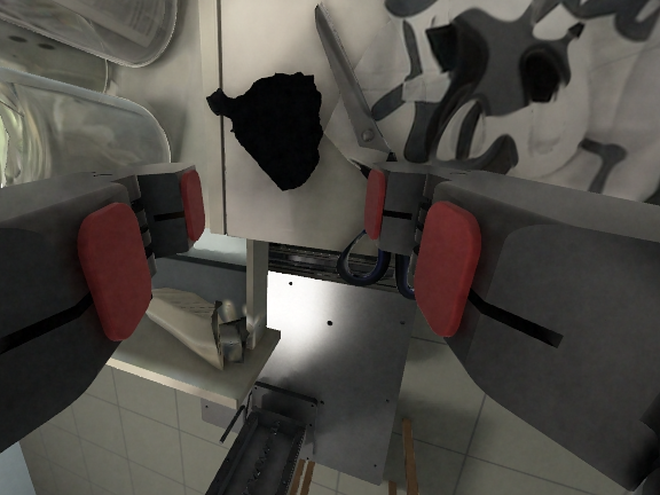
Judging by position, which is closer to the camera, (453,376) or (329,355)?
(329,355)

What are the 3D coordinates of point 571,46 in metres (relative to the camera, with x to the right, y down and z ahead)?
(0.114, -0.099, 0.152)

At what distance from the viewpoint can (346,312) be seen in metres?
0.58

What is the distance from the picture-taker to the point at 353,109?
172 mm

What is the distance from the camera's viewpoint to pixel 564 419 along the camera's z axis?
57 mm

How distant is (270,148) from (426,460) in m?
1.41

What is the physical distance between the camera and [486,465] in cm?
110.7

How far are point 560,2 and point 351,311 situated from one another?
50.1cm

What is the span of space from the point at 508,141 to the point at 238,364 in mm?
358

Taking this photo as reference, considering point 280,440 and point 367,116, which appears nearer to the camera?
point 367,116

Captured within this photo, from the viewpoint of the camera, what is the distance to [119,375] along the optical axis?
1392 mm

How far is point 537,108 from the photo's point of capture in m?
0.16

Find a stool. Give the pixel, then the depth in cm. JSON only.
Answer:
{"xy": [408, 448], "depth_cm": 99.4}

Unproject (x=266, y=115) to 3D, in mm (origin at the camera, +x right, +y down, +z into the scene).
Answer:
(-40, -78, 155)

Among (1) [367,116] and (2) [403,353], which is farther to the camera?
(2) [403,353]

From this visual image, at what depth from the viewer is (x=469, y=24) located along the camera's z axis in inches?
6.10

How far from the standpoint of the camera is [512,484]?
1.11m

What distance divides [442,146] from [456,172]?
69 millimetres
